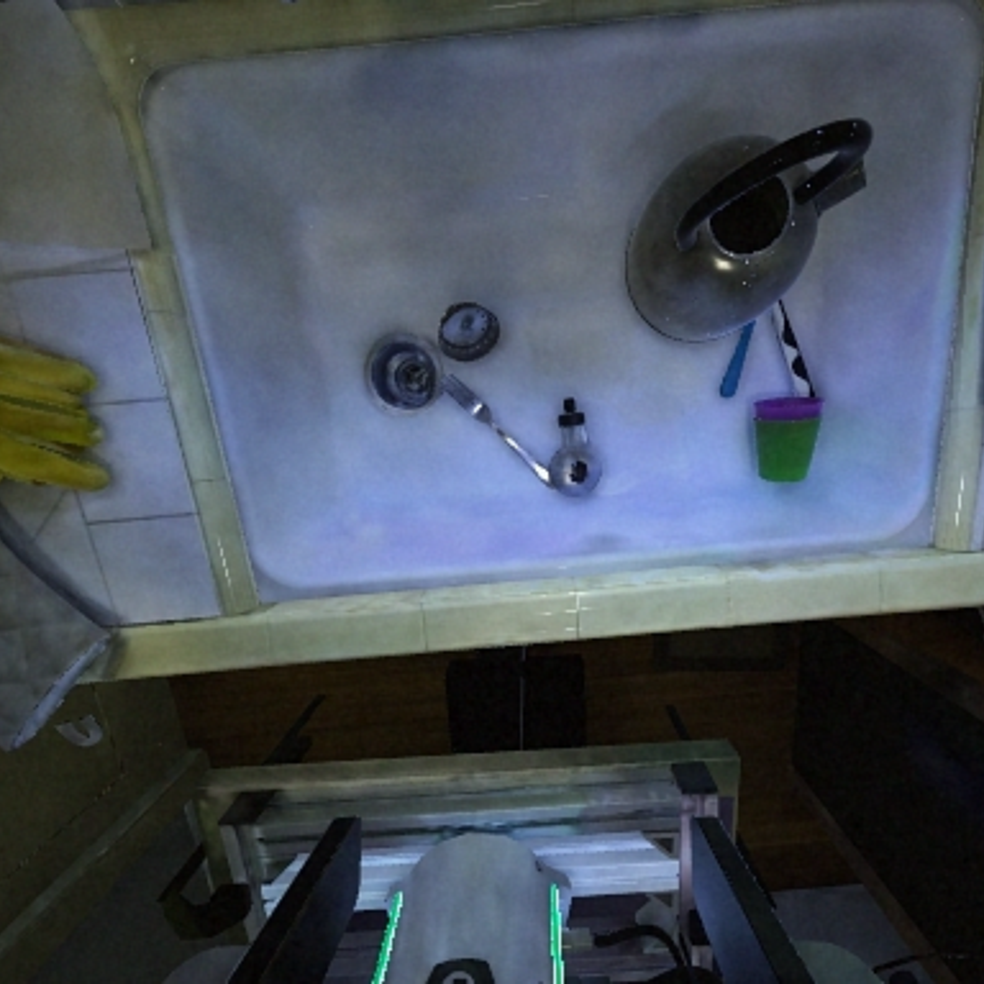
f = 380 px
10 cm forward along the gripper axis — would that still leave it short of the spot at pixel (x=265, y=513)?

Yes.

60 cm forward along the gripper axis — would that still leave it short of the spot at pixel (x=685, y=767)?

No.

50 cm forward along the gripper axis — would that still leave it short of the spot at pixel (x=380, y=608)?

No.

